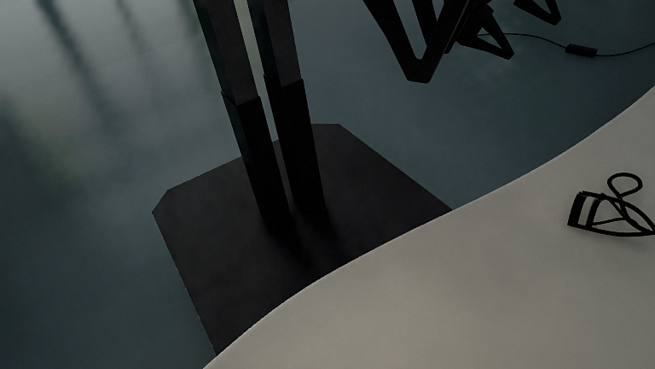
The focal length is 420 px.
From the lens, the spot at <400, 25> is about 9.8 in away.
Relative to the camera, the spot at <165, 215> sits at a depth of 43.4 in.
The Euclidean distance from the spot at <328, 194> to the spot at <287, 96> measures 13.2 in.
